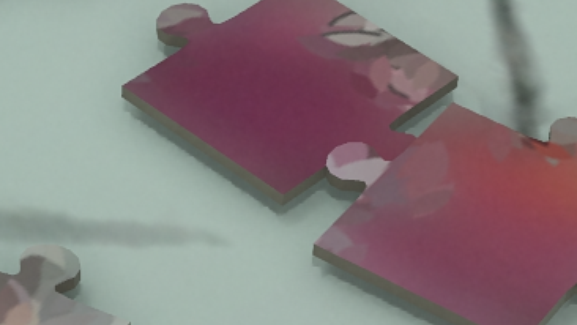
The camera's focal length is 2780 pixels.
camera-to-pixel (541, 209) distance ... 0.342m.
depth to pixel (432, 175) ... 0.345m.
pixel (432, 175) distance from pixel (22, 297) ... 0.055m.
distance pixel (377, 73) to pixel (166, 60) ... 0.027m.
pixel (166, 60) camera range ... 0.359m.
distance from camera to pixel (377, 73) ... 0.360m.
